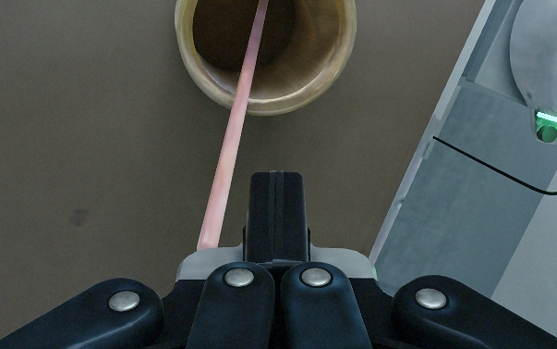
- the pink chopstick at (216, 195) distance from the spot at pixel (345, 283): 14.7 centimeters.
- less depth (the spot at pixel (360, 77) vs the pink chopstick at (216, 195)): The pink chopstick at (216, 195).
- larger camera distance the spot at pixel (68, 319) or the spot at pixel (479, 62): The spot at pixel (479, 62).
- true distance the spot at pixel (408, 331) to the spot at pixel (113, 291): 4.8 centimeters.
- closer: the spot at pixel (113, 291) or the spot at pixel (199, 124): The spot at pixel (113, 291).
